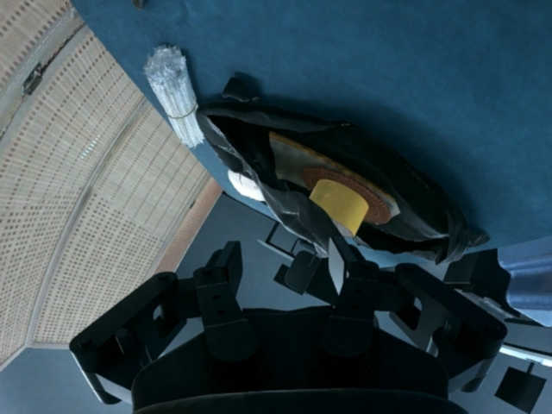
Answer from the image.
**Question:** If you stretched a string from the white booklet located at 287,159 straight to the round brown woven placemat located at 373,202, how long would it be? Report lengths in centimetres. A rough figure will do.
**Answer:** roughly 14 centimetres

**Question:** If you stretched a string from the spot at 102,205 straight to the spot at 147,258, how long would it be? Report lengths in centimetres. A rough figure will do.
**Answer:** roughly 35 centimetres

**Question:** If you stretched a string from the spot at 366,404 straight to the spot at 301,321, how long would it be? Report lengths in centimetres. A rough figure will do.
**Answer:** roughly 6 centimetres

**Question:** If you stretched a string from the spot at 164,372 straight to the spot at 62,182, how long would it be? Report lengths in centimetres. A rough figure will do.
**Answer:** roughly 71 centimetres

**Question:** which of the spot at 122,364 and the round brown woven placemat located at 373,202 does the camera see from farther away
**Answer:** the round brown woven placemat located at 373,202

